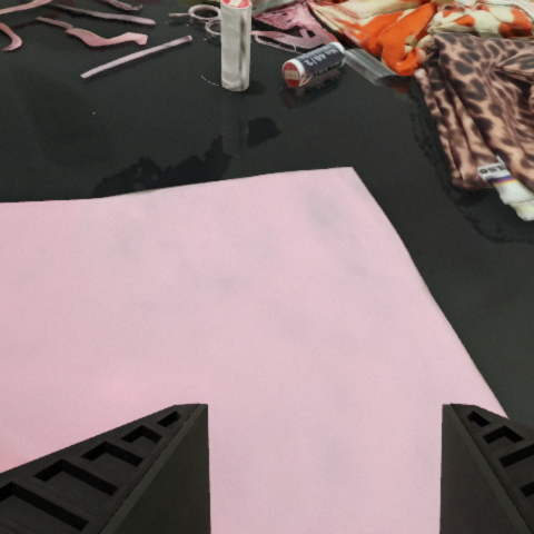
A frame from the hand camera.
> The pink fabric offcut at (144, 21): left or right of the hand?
Looks like left.
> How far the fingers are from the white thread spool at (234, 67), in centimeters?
Around 33.1 cm, I'd say.
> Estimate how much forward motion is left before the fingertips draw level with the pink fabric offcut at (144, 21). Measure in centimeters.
34.4 cm along the approach axis.
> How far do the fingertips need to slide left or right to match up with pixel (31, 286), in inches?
Best guess: 5.2 in left.
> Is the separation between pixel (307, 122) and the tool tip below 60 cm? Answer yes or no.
yes
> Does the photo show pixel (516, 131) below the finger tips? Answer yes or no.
No.
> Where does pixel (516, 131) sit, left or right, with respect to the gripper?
Right!
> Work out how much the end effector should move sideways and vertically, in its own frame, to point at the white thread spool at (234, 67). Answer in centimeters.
You'd move 7.3 cm left and 15.0 cm up.
